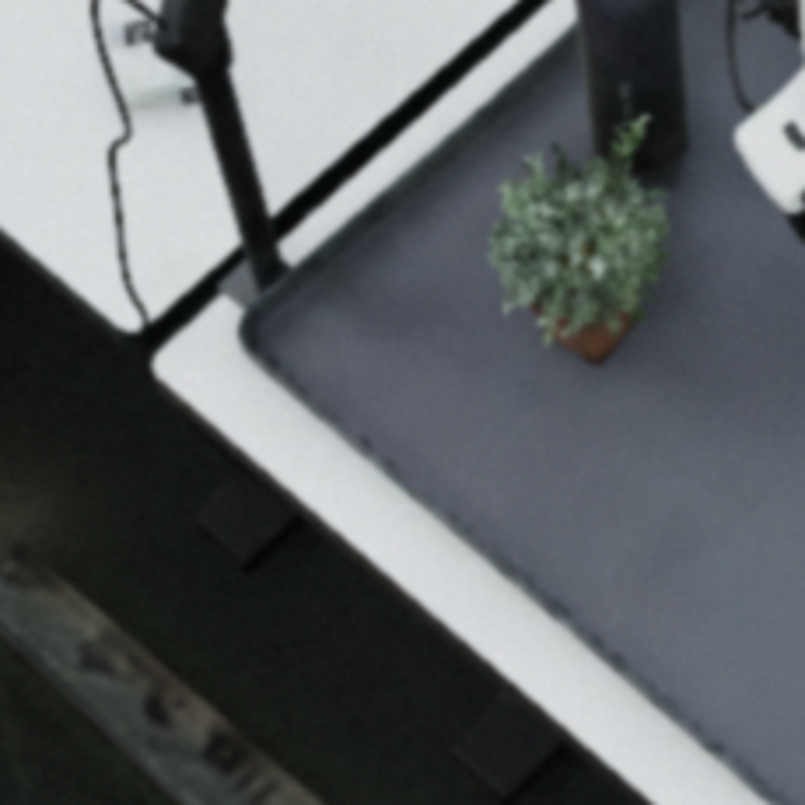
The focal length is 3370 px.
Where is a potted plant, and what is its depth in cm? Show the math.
Location: (579, 264)
Edges: (500, 282), (668, 226)
Size in pixels = √((668 − 500)² + (282 − 226)²) = 177 px
Physical size ≈ 12.2 cm
Distance from the camera = focal length × physical size ÷ size in pixels = 3370 × 12.2 ÷ 177 = 232.3 cm
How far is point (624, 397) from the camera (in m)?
2.40
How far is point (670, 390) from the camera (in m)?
2.40
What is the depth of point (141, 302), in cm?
246.2
